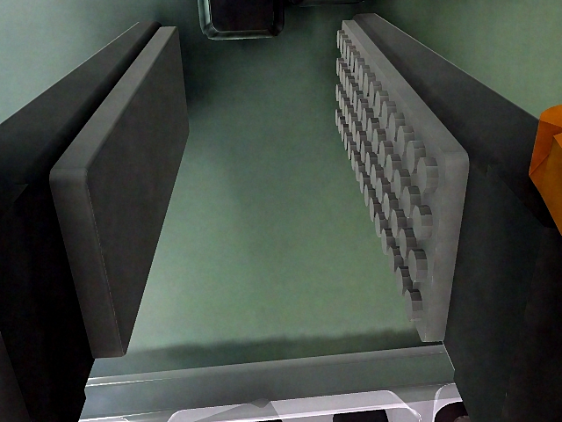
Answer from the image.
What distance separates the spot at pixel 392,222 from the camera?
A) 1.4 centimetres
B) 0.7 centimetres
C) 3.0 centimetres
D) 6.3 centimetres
D)
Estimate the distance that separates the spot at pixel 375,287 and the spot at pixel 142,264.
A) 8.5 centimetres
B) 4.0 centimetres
A)
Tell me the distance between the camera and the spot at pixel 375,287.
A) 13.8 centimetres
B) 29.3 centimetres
A)
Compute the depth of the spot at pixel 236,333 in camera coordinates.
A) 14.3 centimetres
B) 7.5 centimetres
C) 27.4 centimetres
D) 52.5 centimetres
A)
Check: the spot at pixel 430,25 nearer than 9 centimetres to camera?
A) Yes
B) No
B)
